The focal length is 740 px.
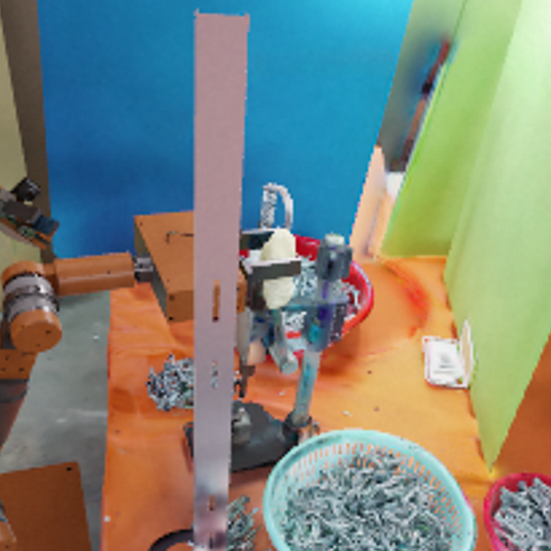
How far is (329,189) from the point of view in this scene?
1522 millimetres

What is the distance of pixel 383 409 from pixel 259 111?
0.605m

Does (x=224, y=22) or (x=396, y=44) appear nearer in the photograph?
(x=224, y=22)

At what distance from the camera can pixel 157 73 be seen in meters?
1.376

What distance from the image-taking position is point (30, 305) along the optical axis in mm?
765

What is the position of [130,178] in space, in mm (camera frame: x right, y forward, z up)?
(-275, 1492, 186)

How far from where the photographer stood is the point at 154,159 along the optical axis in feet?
4.828

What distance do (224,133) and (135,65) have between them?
37.17 inches

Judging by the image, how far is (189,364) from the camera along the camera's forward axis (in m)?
1.336

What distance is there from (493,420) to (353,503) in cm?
29.4

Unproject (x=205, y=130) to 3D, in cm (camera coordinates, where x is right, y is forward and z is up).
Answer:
(-4.2, 48.6, 9.2)

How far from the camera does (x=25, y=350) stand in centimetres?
77.0

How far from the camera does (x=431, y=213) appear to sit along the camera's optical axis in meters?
1.682

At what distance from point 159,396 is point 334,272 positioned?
427 millimetres

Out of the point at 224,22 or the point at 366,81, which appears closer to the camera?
the point at 224,22

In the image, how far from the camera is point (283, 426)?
1225 mm

